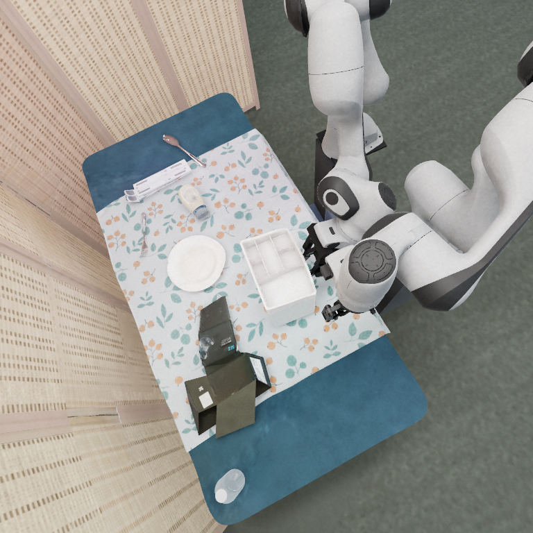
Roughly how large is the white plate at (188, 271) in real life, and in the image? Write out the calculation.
True size ≈ 20.2 cm
Edges: (167, 263), (224, 263)
Size in the image = 224 - 167 = 57 px
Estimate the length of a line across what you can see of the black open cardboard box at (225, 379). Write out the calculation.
True size ≈ 38.2 cm
Edges: (204, 307), (240, 428)
Size in the image = √((240 - 204)² + (428 - 307)²) = 126 px
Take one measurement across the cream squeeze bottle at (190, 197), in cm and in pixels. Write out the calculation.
True size ≈ 7.4 cm
Edges: (182, 204), (199, 191)
Size in the image = √((199 - 182)² + (204 - 191)²) = 21 px
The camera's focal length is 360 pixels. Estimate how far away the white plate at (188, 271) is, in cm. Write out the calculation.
Depth = focal length · true size / size in the image = 360 · 20.2 / 57 = 127.6 cm
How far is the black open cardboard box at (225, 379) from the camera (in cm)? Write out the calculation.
Depth = focal length · true size / size in the image = 360 · 38.2 / 126 = 109.1 cm
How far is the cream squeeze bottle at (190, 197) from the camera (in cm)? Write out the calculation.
Depth = focal length · true size / size in the image = 360 · 7.4 / 21 = 126.9 cm
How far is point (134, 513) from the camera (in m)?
0.970
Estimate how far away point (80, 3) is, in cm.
131.0
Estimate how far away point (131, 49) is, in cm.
157.4
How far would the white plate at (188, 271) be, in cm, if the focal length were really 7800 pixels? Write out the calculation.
Depth = focal length · true size / size in the image = 7800 · 20.2 / 57 = 2764.2 cm
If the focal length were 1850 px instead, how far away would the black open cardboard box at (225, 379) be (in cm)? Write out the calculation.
Depth = focal length · true size / size in the image = 1850 · 38.2 / 126 = 560.9 cm
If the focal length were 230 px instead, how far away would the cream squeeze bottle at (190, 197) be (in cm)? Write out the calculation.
Depth = focal length · true size / size in the image = 230 · 7.4 / 21 = 81.0 cm
